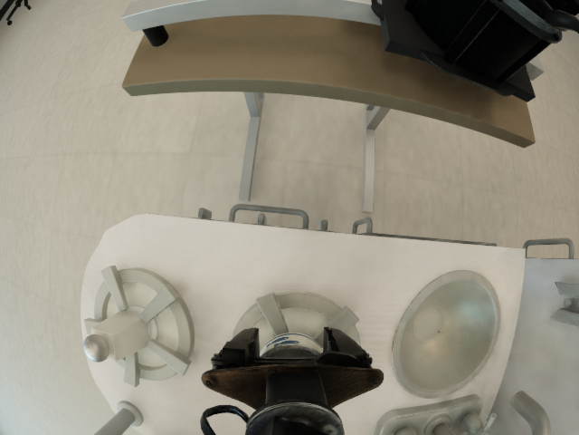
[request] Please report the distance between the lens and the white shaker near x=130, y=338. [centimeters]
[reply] 19.7 cm.
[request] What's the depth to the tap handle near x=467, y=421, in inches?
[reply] 7.8 in.
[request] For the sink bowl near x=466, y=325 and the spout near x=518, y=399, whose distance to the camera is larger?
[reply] The sink bowl.
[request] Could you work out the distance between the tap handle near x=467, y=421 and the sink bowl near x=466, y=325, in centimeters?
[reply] 13.4 cm.
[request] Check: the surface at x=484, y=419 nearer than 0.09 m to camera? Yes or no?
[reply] No.
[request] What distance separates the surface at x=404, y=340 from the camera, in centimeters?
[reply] 28.5 cm.
